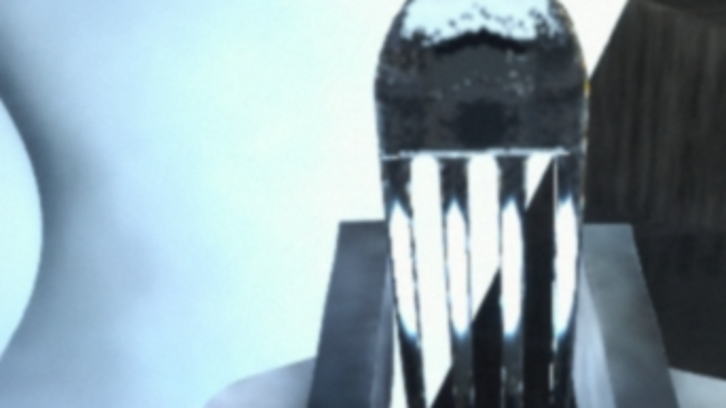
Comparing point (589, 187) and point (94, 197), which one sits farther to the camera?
point (589, 187)

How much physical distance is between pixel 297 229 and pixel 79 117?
0.071 metres

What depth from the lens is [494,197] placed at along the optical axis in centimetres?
28.9

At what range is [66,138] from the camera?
287 millimetres

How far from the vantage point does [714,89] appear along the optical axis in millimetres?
946

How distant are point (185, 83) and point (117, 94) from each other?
2.0 cm

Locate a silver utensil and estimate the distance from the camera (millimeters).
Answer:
(502, 85), 111 millimeters

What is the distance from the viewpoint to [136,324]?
326 mm

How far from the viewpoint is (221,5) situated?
26.1 centimetres

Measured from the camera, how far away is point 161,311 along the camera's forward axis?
0.322 meters

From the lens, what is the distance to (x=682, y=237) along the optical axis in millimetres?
1051

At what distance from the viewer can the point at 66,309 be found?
324 mm

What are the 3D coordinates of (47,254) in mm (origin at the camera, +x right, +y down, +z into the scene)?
(-99, 16, 312)

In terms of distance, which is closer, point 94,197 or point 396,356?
point 94,197

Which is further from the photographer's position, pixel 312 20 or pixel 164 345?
pixel 164 345

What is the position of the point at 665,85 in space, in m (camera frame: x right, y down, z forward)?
(0.308, -0.121, 0.947)

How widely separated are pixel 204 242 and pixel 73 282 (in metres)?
0.047

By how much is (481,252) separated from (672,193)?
30.66 inches
